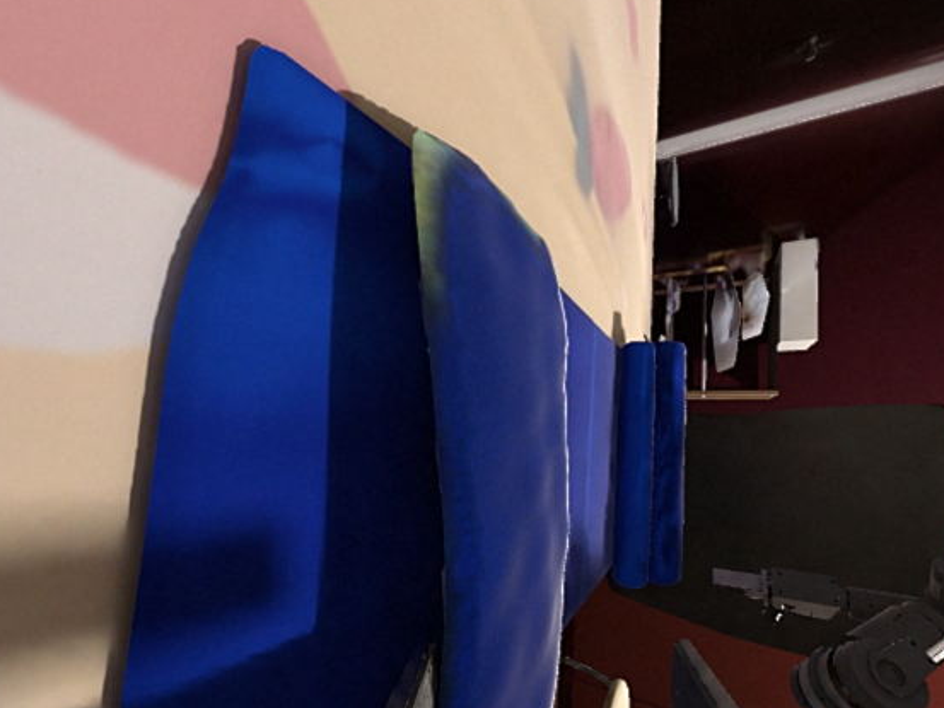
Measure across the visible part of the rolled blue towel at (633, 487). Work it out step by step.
Real span ≈ 31.2 cm
Opposite edges: (629, 586), (639, 341)
Span in the image = √((639 - 629)² + (586 - 341)²) = 245 px
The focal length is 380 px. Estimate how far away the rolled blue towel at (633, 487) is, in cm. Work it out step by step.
Depth = focal length · real span / span in the image = 380 · 31.2 / 245 = 48.4 cm
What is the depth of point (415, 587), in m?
0.165
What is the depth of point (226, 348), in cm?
9.9
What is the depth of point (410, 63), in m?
0.163
